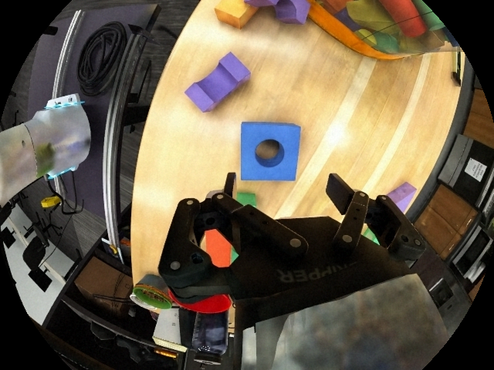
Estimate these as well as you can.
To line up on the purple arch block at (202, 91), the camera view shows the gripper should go up.
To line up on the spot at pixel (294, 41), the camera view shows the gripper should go up.
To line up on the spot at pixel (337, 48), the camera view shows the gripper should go up.
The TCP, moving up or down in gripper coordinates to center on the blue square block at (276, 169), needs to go 2 centimetres down.
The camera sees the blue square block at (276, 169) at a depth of 23 centimetres.
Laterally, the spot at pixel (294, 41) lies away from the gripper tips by 3 centimetres right.
